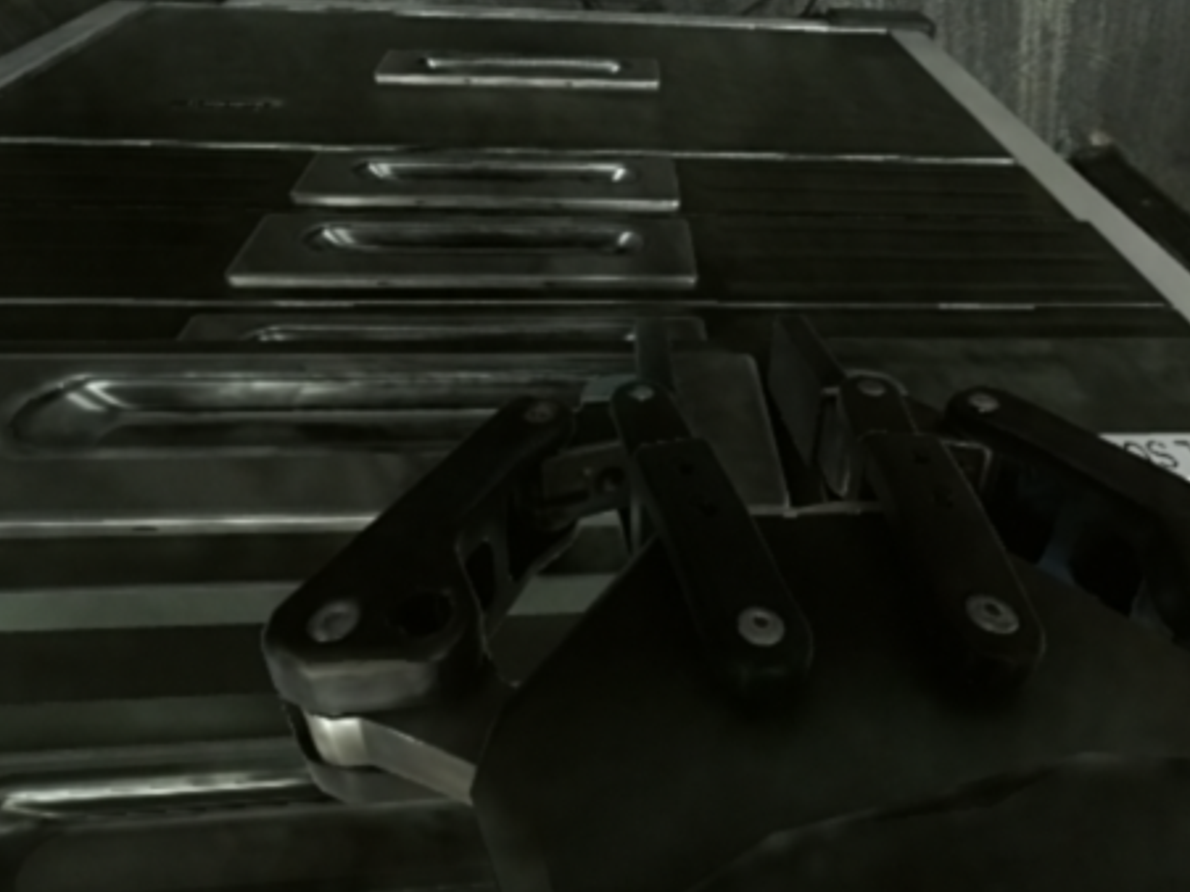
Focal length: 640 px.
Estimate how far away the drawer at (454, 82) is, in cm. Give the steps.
Physical size ≈ 64.2 cm
Edge pixels: (39, 72), (949, 94)
Size in the image = √((949 − 39)² + (94 − 72)²) = 910 px
Depth = focal length × physical size / size in the image = 640 × 64.2 / 910 = 45.2 cm
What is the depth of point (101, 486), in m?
0.14
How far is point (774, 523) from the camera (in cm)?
9.2
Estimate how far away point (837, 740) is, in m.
0.06
